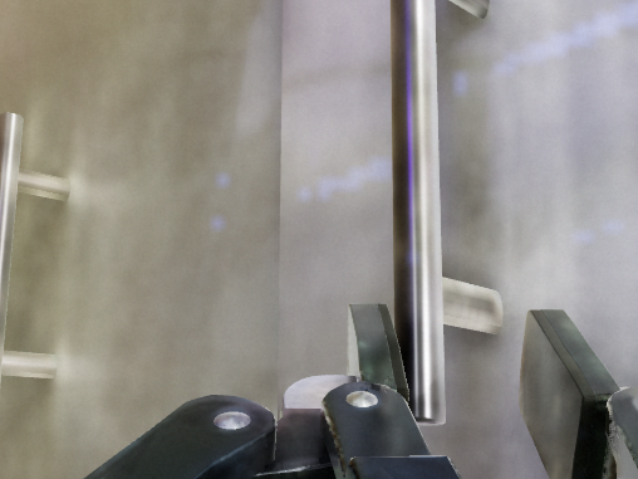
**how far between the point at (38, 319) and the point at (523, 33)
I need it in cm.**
27.1 cm

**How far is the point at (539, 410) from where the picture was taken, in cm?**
15.7 cm

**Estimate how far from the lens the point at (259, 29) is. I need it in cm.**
29.7 cm

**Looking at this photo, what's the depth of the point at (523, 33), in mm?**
204 mm

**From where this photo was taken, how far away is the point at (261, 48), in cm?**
29.4 cm

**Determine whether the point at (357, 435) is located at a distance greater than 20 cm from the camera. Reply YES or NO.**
NO

